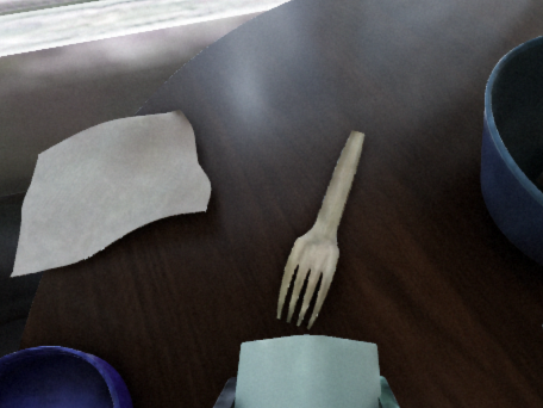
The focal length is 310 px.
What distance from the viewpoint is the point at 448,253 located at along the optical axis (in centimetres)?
17.5

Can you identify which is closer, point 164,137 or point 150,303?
point 150,303

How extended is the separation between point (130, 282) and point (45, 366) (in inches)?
2.16

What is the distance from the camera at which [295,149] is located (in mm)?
235

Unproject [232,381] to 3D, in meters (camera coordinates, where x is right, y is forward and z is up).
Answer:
(-0.014, 0.113, -0.067)

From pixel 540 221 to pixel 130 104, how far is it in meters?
0.869

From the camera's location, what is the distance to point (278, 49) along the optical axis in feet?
1.008

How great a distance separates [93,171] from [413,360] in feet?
0.799

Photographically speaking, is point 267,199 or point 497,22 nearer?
point 267,199

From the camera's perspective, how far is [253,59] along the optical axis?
0.991ft

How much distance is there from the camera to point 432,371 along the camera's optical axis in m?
0.141

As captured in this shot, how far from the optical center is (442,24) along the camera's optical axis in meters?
0.308

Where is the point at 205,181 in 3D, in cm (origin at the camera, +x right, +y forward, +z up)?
(-4.3, 21.9, 1.4)

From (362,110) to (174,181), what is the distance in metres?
0.156

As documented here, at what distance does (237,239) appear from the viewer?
0.199m

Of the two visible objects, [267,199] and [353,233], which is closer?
[353,233]

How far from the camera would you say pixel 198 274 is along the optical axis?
0.189 metres
